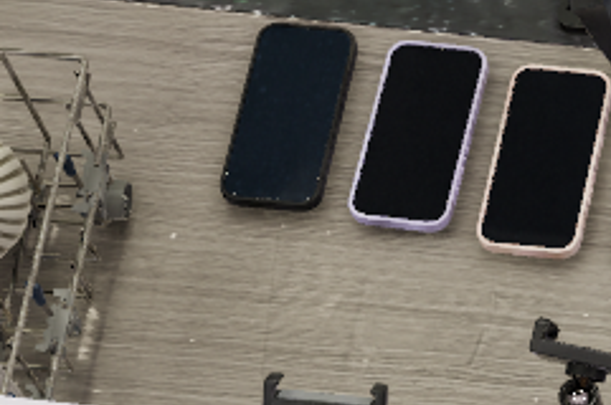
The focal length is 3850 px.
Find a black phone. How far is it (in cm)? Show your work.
Pixel: (308, 56)
Edges: (238, 104), (339, 128)
Span in the image = sqrt((339 - 238)^2 + (128 - 104)^2) = 104 px
Real span: about 8.0 cm
Depth = focal length * real span / span in the image = 3850 * 8.0 / 104 = 296.2 cm
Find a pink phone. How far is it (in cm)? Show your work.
Pixel: (538, 137)
Edges: (494, 150), (595, 172)
Span in the image = sqrt((595 - 494)^2 + (172 - 150)^2) = 103 px
Real span: about 7.7 cm
Depth = focal length * real span / span in the image = 3850 * 7.7 / 103 = 287.8 cm
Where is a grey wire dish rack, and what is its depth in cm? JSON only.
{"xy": [67, 322], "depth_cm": 268.1}
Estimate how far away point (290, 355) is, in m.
2.75
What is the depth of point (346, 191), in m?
2.80
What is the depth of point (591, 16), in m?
2.46
